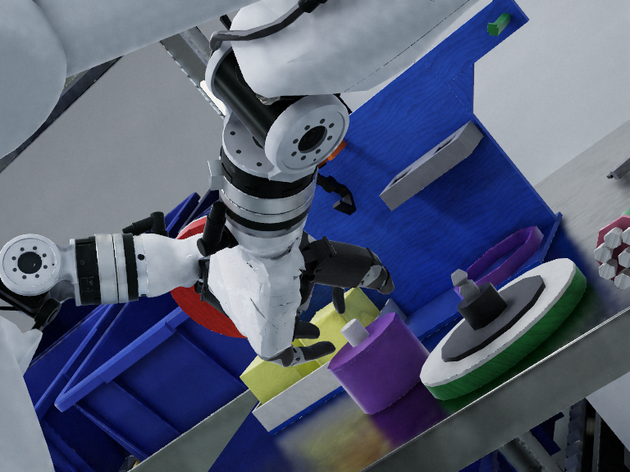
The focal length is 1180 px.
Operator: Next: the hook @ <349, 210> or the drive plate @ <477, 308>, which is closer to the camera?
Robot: It's the drive plate.
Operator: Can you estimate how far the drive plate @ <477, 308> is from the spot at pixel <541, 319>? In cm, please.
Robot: 6.2cm
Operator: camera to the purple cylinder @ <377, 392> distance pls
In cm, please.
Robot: Roughly 93.7cm from the viewpoint.
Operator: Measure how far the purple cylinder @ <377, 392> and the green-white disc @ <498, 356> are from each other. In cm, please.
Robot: Roughly 15.9cm in a straight line.
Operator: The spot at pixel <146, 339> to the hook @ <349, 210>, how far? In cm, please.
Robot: It comes to 48.5cm.
